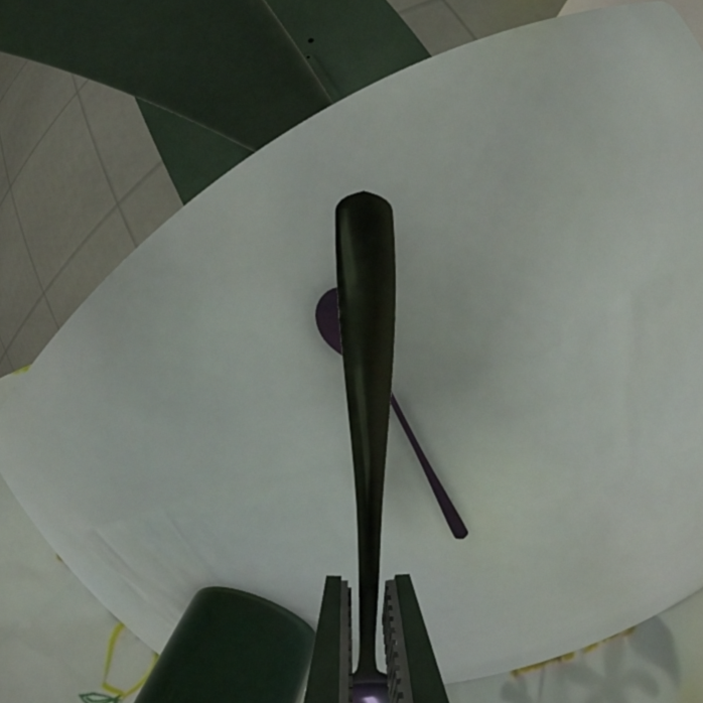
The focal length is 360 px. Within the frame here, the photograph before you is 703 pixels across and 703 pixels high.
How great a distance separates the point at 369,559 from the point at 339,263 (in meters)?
0.073

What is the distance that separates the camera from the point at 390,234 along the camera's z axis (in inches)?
3.21

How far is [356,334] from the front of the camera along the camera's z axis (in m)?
0.080

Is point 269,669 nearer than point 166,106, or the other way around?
point 269,669

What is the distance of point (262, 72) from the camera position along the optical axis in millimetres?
293

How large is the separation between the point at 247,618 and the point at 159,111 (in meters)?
0.868

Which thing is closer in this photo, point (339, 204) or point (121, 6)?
point (339, 204)

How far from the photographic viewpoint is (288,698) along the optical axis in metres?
0.228

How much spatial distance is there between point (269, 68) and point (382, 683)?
46.9cm

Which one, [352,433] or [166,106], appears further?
[166,106]

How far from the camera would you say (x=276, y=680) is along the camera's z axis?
9.20 inches

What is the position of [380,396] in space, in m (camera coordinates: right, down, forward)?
(0.006, 0.010, 0.080)

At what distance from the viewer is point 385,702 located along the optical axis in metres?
0.090

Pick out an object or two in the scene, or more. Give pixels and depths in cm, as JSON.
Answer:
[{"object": "dark purple spoon", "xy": [449, 509], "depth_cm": 23.1}]

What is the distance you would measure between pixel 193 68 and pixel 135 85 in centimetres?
5.5

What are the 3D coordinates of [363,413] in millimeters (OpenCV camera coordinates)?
(3, 14, 80)

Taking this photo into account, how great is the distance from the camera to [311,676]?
2.39 inches

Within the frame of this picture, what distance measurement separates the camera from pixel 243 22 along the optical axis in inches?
8.11
